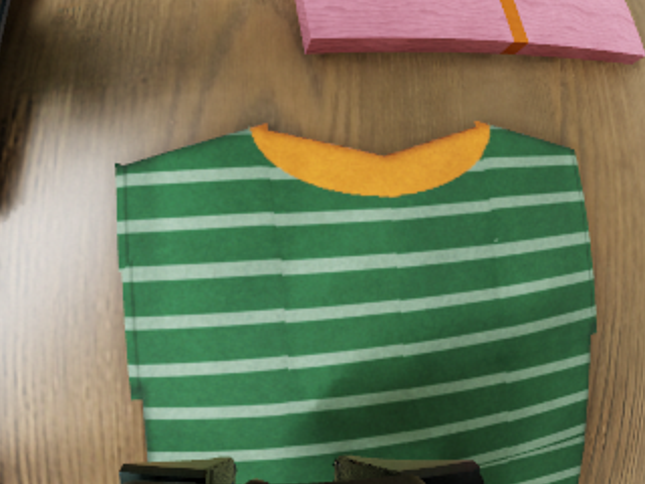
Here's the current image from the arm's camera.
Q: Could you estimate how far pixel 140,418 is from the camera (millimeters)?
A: Roughly 235 mm from the viewpoint.
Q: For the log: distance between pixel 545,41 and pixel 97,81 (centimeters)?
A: approx 30.6 cm
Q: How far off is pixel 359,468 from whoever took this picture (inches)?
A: Around 5.2 in.
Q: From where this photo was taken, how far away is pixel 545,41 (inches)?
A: Its depth is about 11.7 in.
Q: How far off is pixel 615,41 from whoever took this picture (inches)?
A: Depth: 12.5 in.
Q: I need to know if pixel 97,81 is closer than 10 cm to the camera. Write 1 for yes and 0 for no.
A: 0
